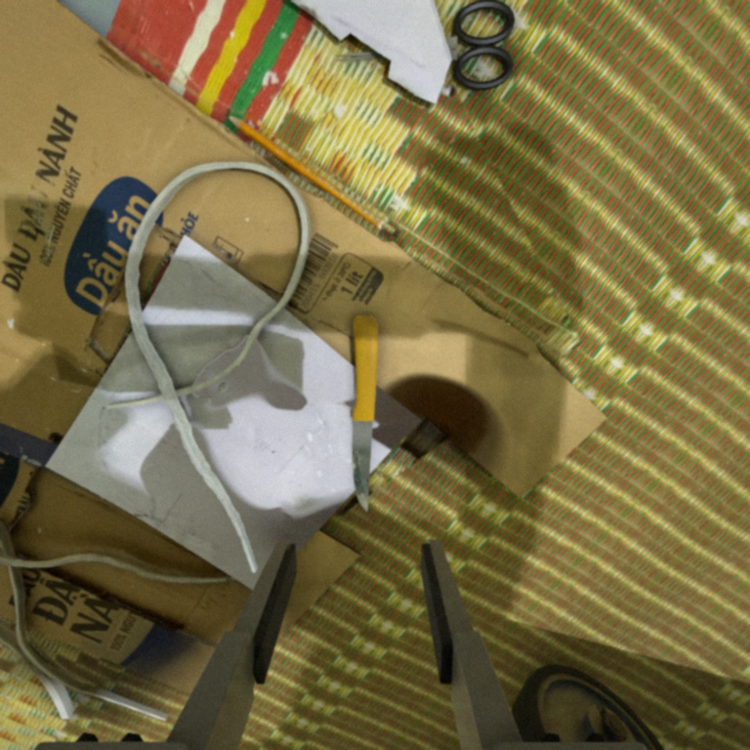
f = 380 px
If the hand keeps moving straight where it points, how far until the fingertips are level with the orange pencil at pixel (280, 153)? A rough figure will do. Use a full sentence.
The approach depth from the fingertips to the orange pencil at pixel (280, 153) is about 20cm.
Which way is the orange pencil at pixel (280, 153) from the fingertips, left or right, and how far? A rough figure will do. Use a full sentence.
Laterally, the orange pencil at pixel (280, 153) lies away from the gripper tips by 7cm to the left.
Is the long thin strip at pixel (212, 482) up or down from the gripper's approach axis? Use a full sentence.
To aim directly at the long thin strip at pixel (212, 482), the end effector must shift, in its own frame, down.
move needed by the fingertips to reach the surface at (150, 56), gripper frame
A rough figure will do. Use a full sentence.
To land the fingertips on the surface at (150, 56), translate the gripper 16cm to the left, 28cm up and 20cm forward.
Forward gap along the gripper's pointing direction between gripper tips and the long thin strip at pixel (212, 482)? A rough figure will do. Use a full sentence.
In the gripper's forward direction, the gap from the tips to the long thin strip at pixel (212, 482) measures 20cm.
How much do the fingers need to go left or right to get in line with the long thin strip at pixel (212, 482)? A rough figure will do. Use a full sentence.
The lateral offset of the long thin strip at pixel (212, 482) from the gripper fingertips is 14cm to the left.
